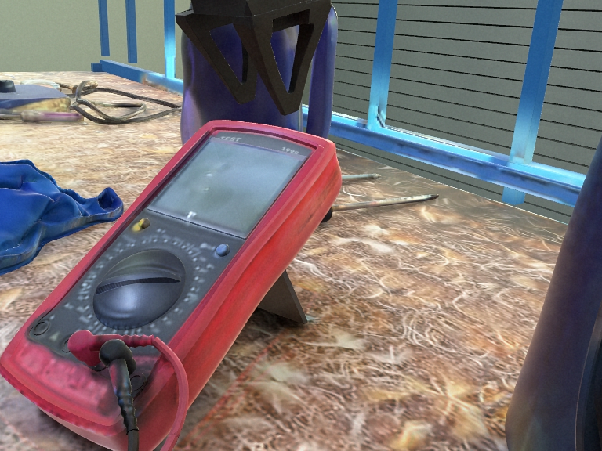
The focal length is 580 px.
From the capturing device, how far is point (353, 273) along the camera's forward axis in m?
0.416

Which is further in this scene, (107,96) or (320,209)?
(107,96)

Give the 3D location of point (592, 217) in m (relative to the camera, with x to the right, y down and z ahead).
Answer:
(0.103, -0.003, 0.206)

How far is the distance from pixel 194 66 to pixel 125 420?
48.4 cm

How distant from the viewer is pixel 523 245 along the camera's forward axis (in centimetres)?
48.9

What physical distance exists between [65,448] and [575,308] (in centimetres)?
20.6

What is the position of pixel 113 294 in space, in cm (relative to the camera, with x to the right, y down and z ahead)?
(-8.0, 3.0, 25.0)

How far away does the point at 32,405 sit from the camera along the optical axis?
26.1 centimetres

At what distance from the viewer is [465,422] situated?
0.878 feet

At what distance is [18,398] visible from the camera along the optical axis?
0.872 ft

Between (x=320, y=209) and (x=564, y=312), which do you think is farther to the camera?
(x=320, y=209)

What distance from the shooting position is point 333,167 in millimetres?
292

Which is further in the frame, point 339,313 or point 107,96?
point 107,96

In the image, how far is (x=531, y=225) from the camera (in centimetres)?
53.9

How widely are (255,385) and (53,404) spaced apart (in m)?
0.096

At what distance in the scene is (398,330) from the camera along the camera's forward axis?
0.344 meters

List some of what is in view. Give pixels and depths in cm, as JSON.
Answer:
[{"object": "looped power cord", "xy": [88, 90], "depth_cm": 102.3}, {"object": "red digital multimeter", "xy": [81, 352], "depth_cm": 21.9}]
